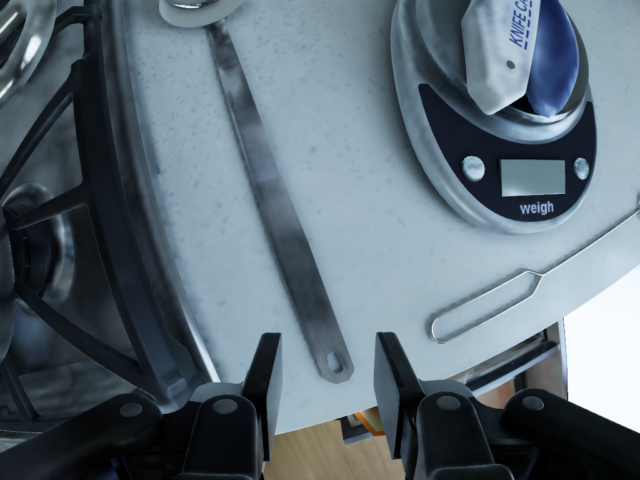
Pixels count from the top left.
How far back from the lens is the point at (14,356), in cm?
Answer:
21.1
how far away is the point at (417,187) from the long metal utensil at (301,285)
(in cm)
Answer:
8.9
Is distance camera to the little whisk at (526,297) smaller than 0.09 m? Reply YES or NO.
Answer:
NO
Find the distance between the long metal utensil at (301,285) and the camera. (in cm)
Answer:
18.5
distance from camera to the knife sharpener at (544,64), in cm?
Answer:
13.2
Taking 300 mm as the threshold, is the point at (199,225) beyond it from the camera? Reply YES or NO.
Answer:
NO
